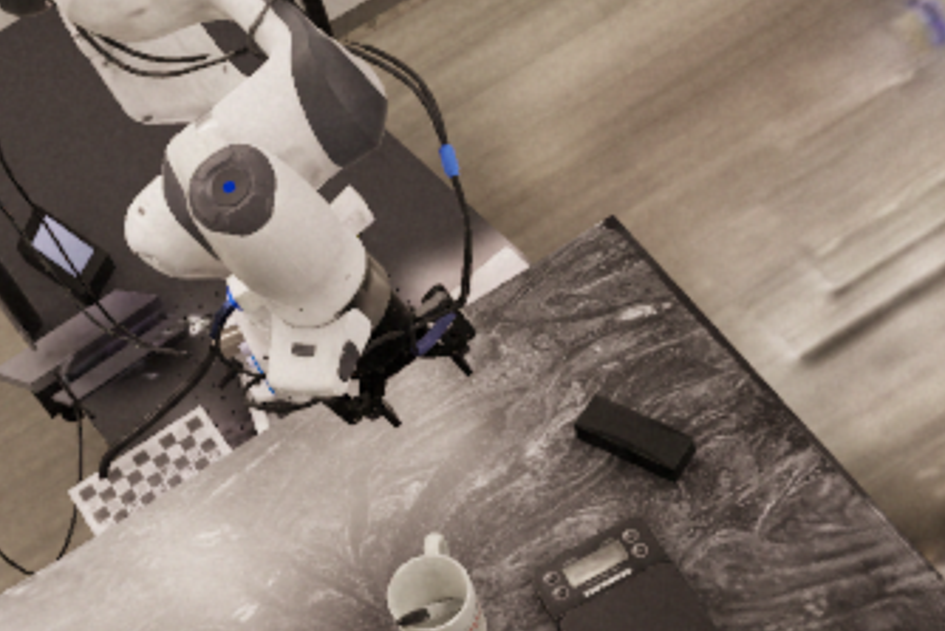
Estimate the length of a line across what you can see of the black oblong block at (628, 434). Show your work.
Real size ≈ 12.5 cm
Opposite edges: (580, 413), (689, 462)
Size in pixels = √((689 - 580)² + (462 - 413)²) = 120 px
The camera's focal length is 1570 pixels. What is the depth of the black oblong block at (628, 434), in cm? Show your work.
Depth = focal length · real size / size in pixels = 1570 · 12.5 / 120 = 163.5 cm
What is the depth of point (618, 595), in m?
1.527
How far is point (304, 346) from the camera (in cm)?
123.0
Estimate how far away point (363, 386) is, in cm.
138.6
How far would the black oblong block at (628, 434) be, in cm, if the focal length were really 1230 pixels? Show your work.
Depth = focal length · real size / size in pixels = 1230 · 12.5 / 120 = 128.1 cm
